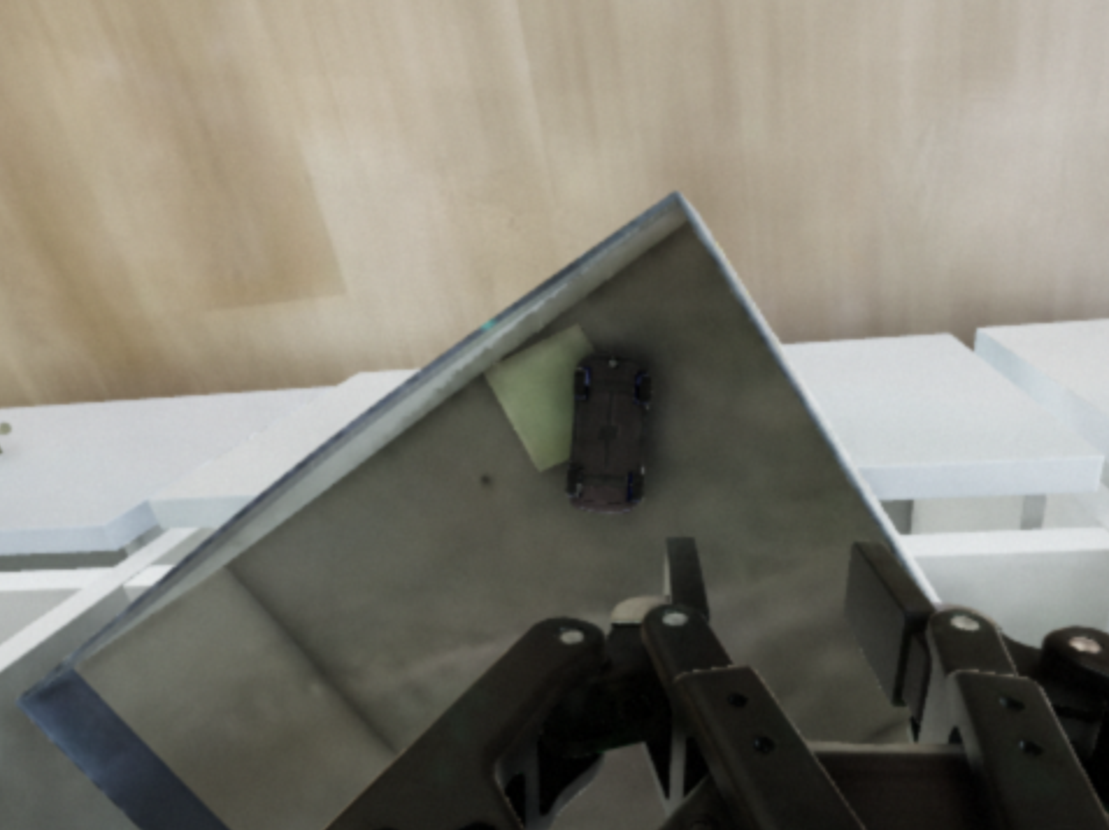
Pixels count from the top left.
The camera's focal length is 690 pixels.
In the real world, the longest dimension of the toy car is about 3 inches.
